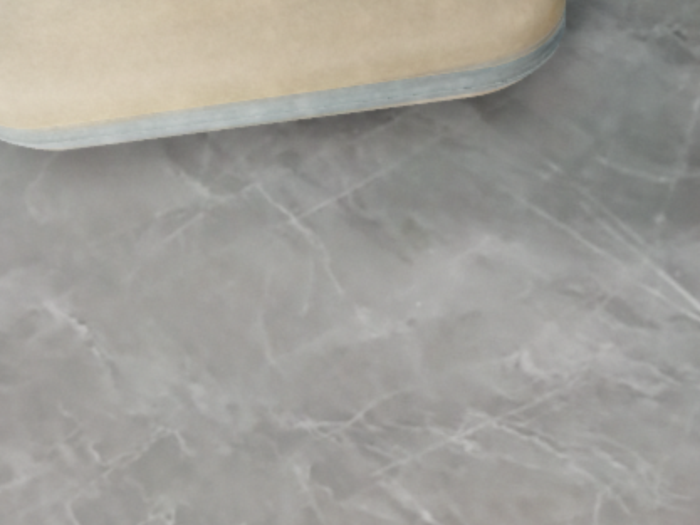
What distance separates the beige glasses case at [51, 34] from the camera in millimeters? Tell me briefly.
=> The depth is 207mm.
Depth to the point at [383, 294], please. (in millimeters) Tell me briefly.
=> I'd estimate 238mm.
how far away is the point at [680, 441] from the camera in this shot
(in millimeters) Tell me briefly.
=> 227mm or so.
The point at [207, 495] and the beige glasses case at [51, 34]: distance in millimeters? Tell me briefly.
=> About 141mm apart.
